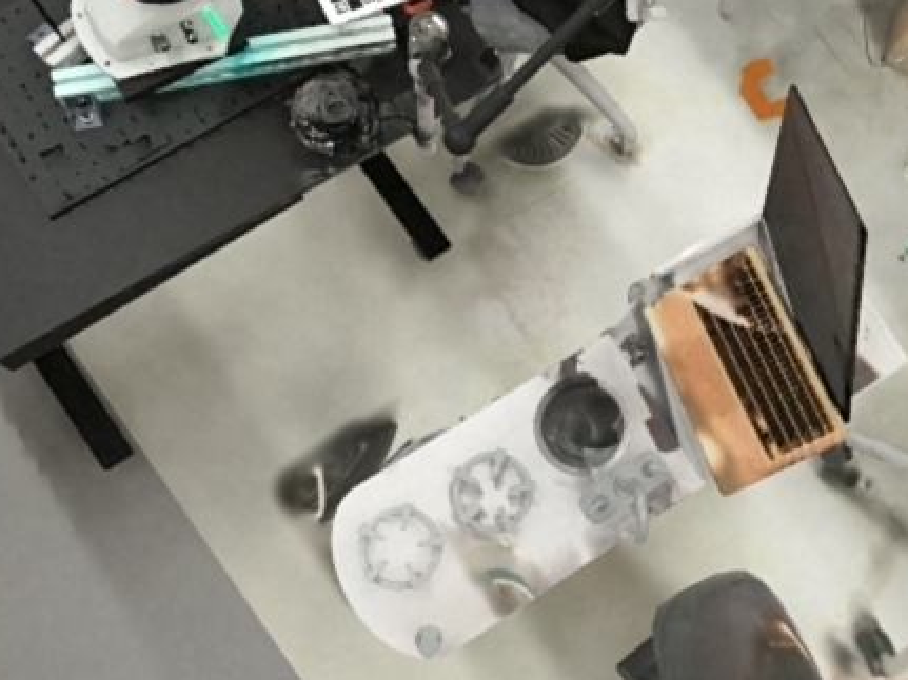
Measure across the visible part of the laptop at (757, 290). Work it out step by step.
Real size ≈ 31.6 cm
Edge pixels: (653, 335), (867, 243)
Size in the image = sqrt((867 - 653)^2 + (335 - 243)^2) = 233 px
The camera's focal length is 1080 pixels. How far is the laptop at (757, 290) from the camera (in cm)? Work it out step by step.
Depth = focal length * real size / size in the image = 1080 * 31.6 / 233 = 146.5 cm
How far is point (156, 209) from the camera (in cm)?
149.6
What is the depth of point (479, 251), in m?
2.35
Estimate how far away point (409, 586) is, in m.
1.71
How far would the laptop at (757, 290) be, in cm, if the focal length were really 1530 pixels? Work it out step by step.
Depth = focal length * real size / size in the image = 1530 * 31.6 / 233 = 207.5 cm
